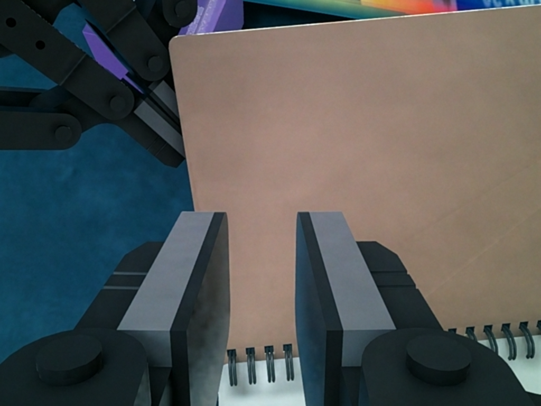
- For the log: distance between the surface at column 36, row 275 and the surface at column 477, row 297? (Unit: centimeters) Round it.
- 21 cm
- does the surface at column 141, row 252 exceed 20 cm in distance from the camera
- No
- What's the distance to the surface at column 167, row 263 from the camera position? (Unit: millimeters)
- 65 mm
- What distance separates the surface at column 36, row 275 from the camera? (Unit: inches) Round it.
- 11 in
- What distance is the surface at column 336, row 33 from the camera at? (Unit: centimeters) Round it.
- 17 cm
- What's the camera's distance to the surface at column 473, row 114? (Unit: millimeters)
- 191 mm
